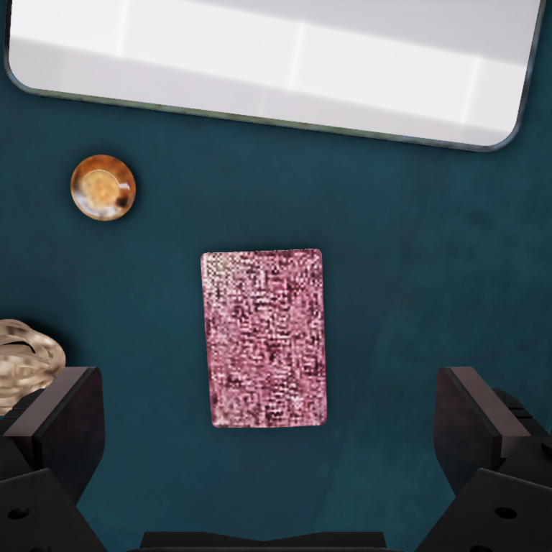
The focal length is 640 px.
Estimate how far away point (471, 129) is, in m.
0.28
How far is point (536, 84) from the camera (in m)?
0.28
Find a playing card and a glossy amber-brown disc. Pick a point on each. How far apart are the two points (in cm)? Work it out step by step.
Playing card: pixel (276, 383), depth ≈ 31.1 cm
Glossy amber-brown disc: pixel (102, 183), depth ≈ 28.9 cm
Gap across the image ≈ 12.2 cm
Depth gap = 31.1 - 28.9 = 2.2 cm
Straight-line distance = sqrt(gap across the image^2 + depth gap^2) = sqrt(12.2^2 + 2.2^2) = 12.4 cm
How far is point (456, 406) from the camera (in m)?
0.13
